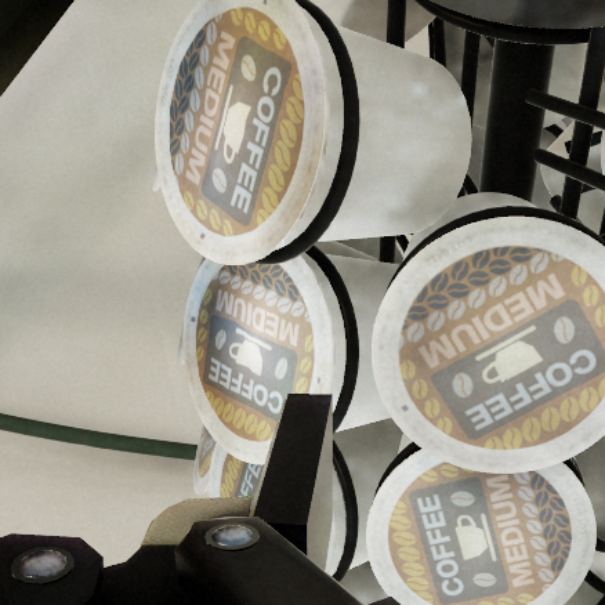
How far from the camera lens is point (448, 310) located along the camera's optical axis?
0.199m

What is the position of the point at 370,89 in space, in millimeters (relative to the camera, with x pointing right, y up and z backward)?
(12, 37, -197)

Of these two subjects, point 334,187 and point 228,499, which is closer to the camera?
point 228,499

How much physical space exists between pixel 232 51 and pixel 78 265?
47.9cm

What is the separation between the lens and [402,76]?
20.6 centimetres

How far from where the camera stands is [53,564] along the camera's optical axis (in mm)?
111

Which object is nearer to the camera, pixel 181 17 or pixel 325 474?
pixel 325 474

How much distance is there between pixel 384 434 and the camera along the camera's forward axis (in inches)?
11.47

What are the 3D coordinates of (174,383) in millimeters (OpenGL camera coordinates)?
(-67, -43, -595)

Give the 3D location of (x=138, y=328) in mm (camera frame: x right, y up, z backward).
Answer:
(-90, -14, -626)

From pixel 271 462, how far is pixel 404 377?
7.1 cm

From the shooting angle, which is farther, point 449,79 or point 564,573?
point 564,573

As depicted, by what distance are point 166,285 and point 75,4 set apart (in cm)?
33.9

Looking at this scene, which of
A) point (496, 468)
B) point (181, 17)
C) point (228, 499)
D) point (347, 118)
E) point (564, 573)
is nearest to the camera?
point (228, 499)

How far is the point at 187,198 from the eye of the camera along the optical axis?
214mm

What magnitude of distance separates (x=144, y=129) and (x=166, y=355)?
0.216 m

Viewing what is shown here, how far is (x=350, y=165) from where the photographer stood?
19.0 centimetres

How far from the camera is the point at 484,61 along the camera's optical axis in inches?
11.15

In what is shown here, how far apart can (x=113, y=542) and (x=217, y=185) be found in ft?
1.149

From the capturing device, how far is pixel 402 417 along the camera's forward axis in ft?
0.679

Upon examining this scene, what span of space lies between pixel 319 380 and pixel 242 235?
0.040 meters

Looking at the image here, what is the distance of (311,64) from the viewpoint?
186mm

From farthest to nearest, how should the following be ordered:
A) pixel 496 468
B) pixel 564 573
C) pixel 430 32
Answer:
pixel 430 32 → pixel 564 573 → pixel 496 468
